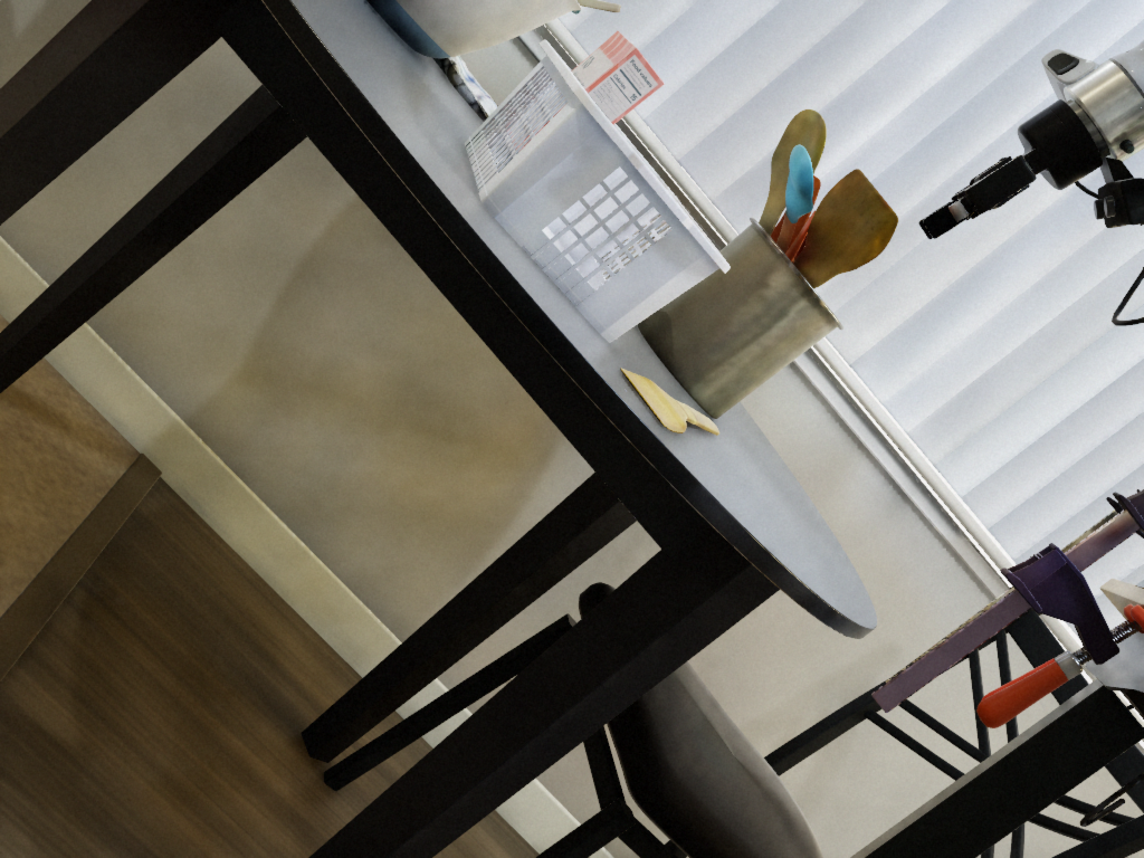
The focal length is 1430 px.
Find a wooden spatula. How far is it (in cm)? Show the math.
Position in the image: (840, 216)
Edge pixels: (818, 206), (865, 264)
Apparent span = sqrt((865 - 818)**2 + (264 - 206)**2) = 75 px
Physical span ~ 7.0 cm
Distance = focal length * physical span / apparent span = 1430 * 7.0 / 75 = 133.5 cm
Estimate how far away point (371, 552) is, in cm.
221.5
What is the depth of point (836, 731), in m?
2.039
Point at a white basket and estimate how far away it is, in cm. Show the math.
Position in the image: (575, 175)
Edge pixels: (523, 249), (640, 151)
Apparent span = sqrt((640 - 523)**2 + (249 - 151)**2) = 153 px
Physical span ~ 11.9 cm
Distance = focal length * physical span / apparent span = 1430 * 11.9 / 153 = 111.2 cm
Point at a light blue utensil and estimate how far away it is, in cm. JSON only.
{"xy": [799, 160], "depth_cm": 131.3}
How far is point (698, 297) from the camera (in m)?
1.410
